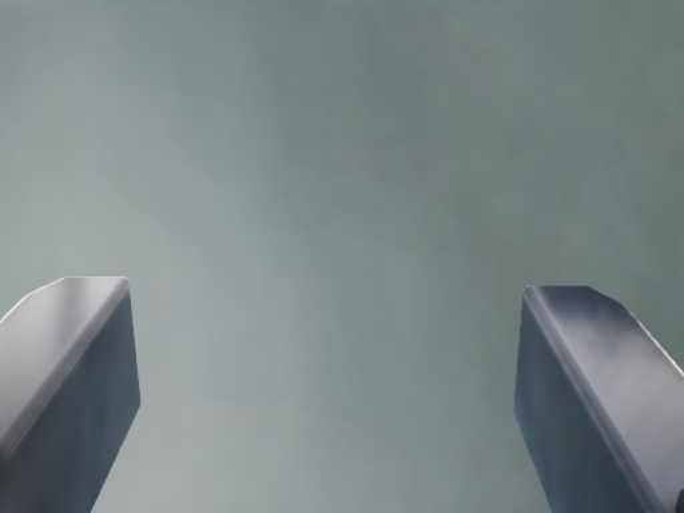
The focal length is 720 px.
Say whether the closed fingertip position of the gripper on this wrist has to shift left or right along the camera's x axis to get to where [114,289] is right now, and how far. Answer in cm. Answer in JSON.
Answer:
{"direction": "left", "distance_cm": 2.1}

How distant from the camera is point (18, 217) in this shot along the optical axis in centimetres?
17.1

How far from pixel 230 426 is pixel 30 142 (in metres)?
0.08

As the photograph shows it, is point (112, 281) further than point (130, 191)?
No

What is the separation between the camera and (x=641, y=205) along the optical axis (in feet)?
0.55

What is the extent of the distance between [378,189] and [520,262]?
0.122 feet

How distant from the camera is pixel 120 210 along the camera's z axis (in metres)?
0.17

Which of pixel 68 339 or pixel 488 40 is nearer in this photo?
pixel 68 339

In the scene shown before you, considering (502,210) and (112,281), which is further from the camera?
(502,210)

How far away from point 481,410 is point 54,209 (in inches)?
4.37

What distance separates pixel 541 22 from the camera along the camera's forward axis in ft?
0.56

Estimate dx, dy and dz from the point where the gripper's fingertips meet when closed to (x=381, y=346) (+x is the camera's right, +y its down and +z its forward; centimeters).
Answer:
(1.1, 1.1, 8.7)

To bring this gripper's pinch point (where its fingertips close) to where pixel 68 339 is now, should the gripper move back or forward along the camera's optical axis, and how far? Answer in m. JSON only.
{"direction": "back", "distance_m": 0.018}

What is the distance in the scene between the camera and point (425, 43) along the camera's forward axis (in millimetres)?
170

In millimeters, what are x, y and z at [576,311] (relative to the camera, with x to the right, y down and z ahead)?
(23, 5, 70)

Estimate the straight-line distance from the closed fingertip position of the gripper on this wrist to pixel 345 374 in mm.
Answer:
89

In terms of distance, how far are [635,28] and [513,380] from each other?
0.09m

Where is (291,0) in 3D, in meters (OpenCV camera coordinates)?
(-0.012, -0.061, 0.172)

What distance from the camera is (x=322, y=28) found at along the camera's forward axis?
0.17m

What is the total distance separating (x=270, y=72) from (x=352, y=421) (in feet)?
0.28

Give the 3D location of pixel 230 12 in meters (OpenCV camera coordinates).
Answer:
(-0.027, -0.058, 0.172)

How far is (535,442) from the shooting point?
0.236 feet

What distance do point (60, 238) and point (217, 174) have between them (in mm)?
40

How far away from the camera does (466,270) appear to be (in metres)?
0.17

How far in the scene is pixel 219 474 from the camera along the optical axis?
16.6cm
